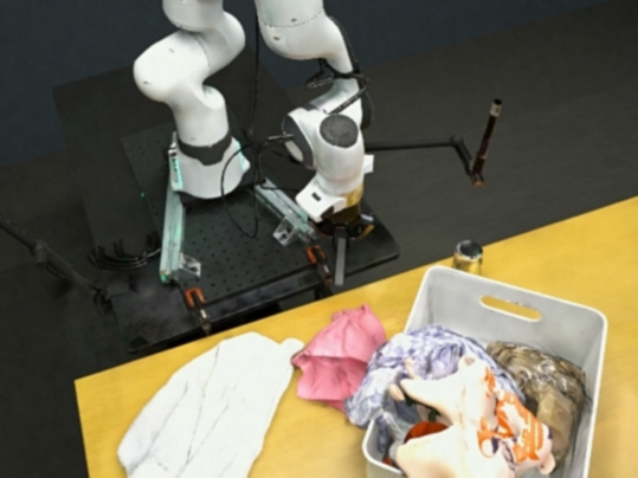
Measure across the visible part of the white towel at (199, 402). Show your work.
True size ≈ 20.5 cm
Edge pixels: (162, 387), (267, 431)
Apparent size = √((267 - 162)² + (431 - 387)²) = 114 px
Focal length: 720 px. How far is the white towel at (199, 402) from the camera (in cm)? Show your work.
Distance = focal length · true size / apparent size = 720 · 20.5 / 114 = 129.5 cm
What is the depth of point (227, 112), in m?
1.921
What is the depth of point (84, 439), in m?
1.252
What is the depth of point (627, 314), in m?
1.340
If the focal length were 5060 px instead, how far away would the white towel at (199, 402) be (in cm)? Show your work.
Distance = focal length · true size / apparent size = 5060 · 20.5 / 114 = 909.9 cm
